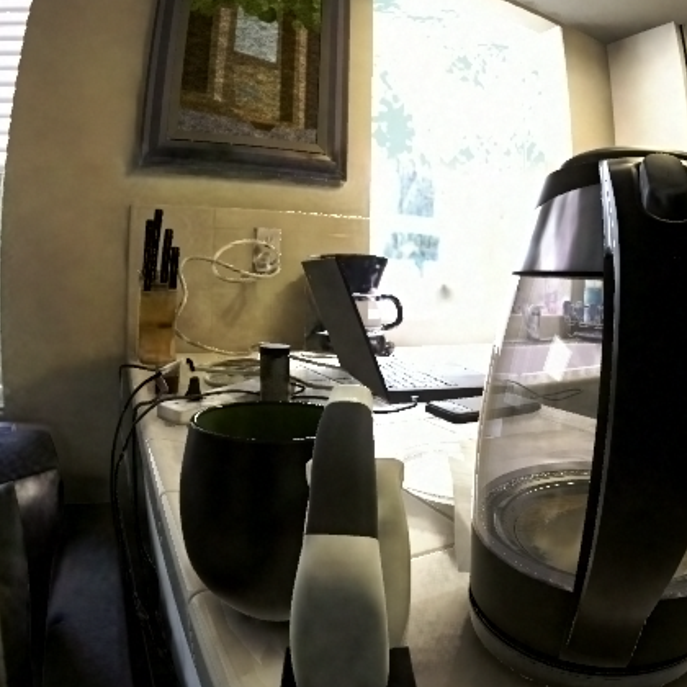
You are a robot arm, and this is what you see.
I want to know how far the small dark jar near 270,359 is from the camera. Somewhere near 70.0 centimetres.
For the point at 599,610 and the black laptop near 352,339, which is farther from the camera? The black laptop near 352,339 sits farther back.
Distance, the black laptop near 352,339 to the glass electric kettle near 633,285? About 72.4 centimetres.
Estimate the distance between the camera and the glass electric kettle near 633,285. I'd estimate 11.3 centimetres.
